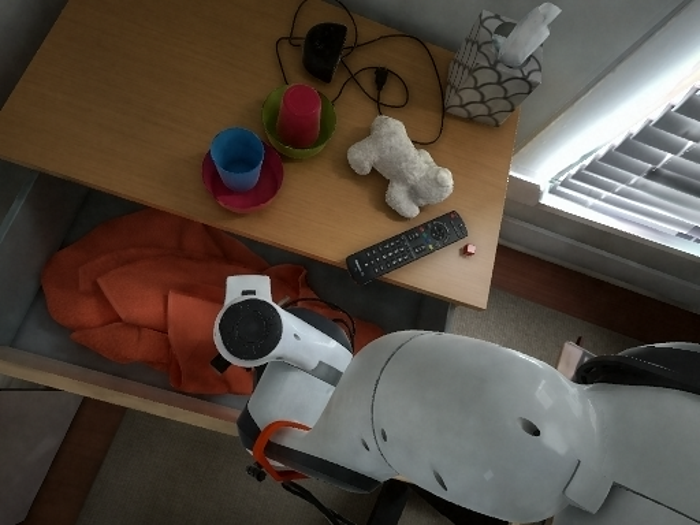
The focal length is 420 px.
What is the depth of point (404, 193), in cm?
68.4
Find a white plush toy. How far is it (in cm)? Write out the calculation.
Location: (383, 140)
Edges: (368, 136), (434, 204)
Span in pixels = √((434 - 368)² + (204 - 136)²) = 95 px
Physical span ≈ 15.1 cm
Distance from the camera = focal length · physical span / span in pixels = 420 · 15.1 / 95 = 66.8 cm
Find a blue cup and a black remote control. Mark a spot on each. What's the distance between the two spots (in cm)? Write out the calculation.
Blue cup: pixel (241, 149), depth ≈ 65.3 cm
Black remote control: pixel (408, 241), depth ≈ 67.6 cm
Offset in the image plane ≈ 29.5 cm
Depth offset = 67.6 - 65.3 = 2.3 cm
Straight-line distance = √(offset in the image plane² + depth offset²) = √(29.5² + 2.3²) = 29.6 cm
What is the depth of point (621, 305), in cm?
163.4
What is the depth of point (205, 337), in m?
0.776
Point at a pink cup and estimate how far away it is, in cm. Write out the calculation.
Location: (301, 130)
Edges: (296, 147), (300, 85)
Span in pixels = √((300 - 296)² + (147 - 85)²) = 62 px
Physical span ≈ 9.7 cm
Distance from the camera = focal length · physical span / span in pixels = 420 · 9.7 / 62 = 65.7 cm
